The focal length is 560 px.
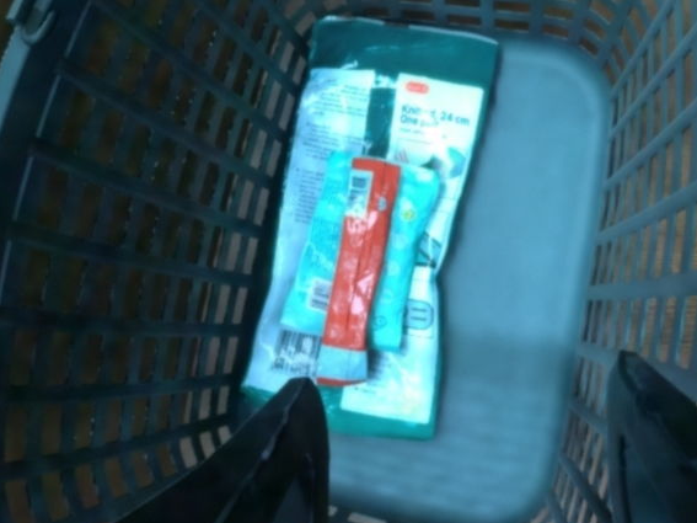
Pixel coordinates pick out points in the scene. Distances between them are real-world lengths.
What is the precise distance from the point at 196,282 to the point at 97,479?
0.434 feet

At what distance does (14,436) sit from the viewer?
0.29 metres

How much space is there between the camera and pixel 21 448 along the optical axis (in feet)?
0.97

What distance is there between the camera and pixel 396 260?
362mm

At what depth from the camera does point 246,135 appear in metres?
0.46

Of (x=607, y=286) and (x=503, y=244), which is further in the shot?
(x=503, y=244)

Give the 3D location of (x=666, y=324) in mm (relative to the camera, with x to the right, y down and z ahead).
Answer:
(227, 54, 357)

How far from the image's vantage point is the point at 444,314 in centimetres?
37.8

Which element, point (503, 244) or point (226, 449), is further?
point (503, 244)

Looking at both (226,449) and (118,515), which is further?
(118,515)

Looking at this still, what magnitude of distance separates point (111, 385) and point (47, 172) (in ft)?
0.39

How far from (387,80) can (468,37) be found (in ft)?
0.22

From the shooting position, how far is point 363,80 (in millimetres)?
381

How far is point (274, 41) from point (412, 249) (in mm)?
239

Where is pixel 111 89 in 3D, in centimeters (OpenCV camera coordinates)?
(-11.3, -7.4, 23.6)

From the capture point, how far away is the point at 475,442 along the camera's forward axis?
365 millimetres

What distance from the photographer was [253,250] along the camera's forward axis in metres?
0.45
